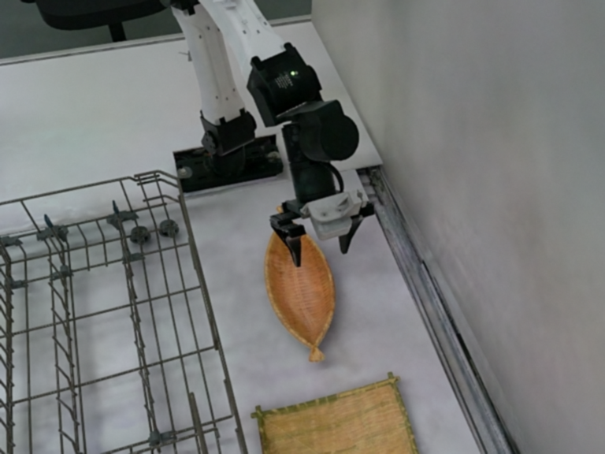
**Question:** For the log: distance between the wire dish rack at (154, 437) and the orange leaf shaped plate at (301, 286)?
**Answer:** around 12.9 inches

**Question:** What distance is the orange leaf shaped plate at (301, 286) from the camera at?
**Answer:** around 37.4 inches

**Question:** If I'm looking through this camera, how far away is the wire dish rack at (154, 437)?
**Answer:** around 29.8 inches

